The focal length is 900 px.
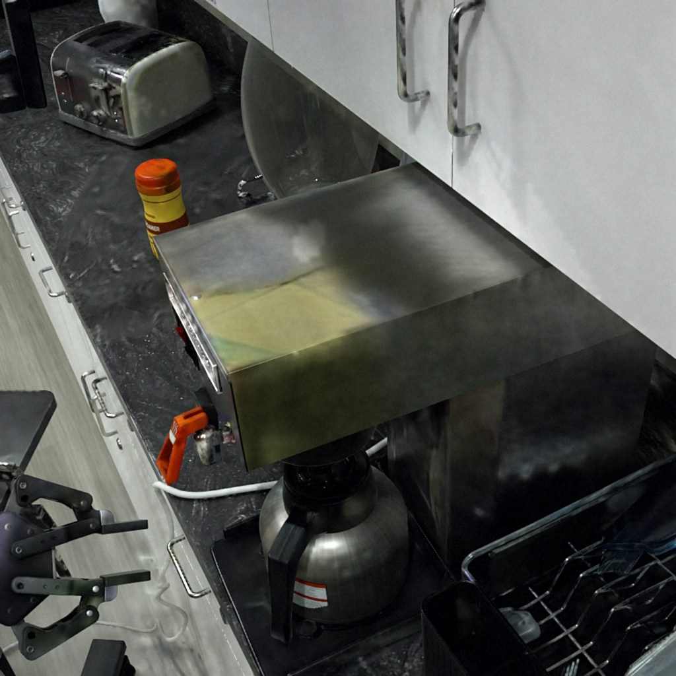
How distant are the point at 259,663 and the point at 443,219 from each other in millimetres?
507

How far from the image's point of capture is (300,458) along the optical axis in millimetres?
828

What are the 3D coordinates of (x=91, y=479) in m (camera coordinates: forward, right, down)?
(2.323, -0.636, 0.365)

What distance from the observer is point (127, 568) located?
2.096 m

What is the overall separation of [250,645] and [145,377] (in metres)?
0.503

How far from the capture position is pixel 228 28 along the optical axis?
2181 mm

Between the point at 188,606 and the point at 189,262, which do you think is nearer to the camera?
the point at 189,262

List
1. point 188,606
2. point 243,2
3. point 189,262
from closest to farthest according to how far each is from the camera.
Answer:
point 189,262 < point 243,2 < point 188,606

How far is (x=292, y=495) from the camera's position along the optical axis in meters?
0.921

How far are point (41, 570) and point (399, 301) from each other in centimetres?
34.2

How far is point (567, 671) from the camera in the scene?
718 mm

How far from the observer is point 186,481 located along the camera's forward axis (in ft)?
3.870

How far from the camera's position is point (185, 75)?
1956 millimetres

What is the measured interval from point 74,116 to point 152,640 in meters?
1.166

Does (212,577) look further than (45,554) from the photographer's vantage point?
Yes

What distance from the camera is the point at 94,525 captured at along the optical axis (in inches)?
27.56

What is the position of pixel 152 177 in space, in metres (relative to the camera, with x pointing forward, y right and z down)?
(1.474, -0.304, -0.263)
